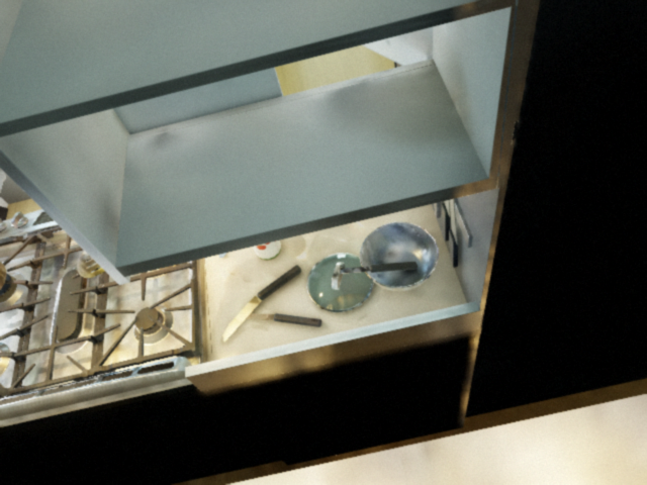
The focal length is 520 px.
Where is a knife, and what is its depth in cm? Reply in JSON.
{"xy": [228, 330], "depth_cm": 134.0}
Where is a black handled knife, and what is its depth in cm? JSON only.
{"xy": [285, 317], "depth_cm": 132.1}
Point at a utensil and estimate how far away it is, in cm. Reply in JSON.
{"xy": [388, 268], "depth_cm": 130.5}
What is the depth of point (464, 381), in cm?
153.3
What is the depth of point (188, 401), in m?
1.375
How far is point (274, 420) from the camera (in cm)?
154.1
